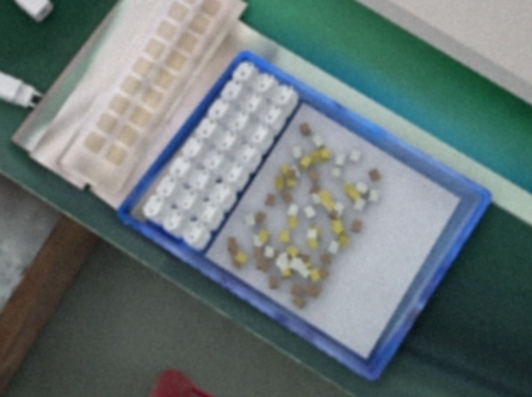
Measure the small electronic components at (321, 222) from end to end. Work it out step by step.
Actual span ≈ 27.4 cm
Endpoints: (253, 180), (412, 278)
Span in the image = √((412 − 253)² + (278 − 180)²) = 187 px
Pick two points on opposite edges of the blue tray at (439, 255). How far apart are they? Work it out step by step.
Actual span ≈ 44.1 cm
Endpoints: (180, 127), (434, 289)
Span in the image = √((434 − 180)² + (289 − 127)²) = 301 px
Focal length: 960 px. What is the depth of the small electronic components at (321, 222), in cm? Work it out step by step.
Depth = focal length × actual span / span in the image = 960 × 27.4 / 187 = 140.7 cm
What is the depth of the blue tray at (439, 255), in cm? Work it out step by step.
Depth = focal length × actual span / span in the image = 960 × 44.1 / 301 = 140.7 cm
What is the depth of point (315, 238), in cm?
138.9
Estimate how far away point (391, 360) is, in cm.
138.3
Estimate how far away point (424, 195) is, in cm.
142.4
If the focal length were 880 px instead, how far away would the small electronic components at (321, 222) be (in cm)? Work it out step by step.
Depth = focal length × actual span / span in the image = 880 × 27.4 / 187 = 128.9 cm
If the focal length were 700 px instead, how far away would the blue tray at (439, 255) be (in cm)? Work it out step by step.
Depth = focal length × actual span / span in the image = 700 × 44.1 / 301 = 102.6 cm
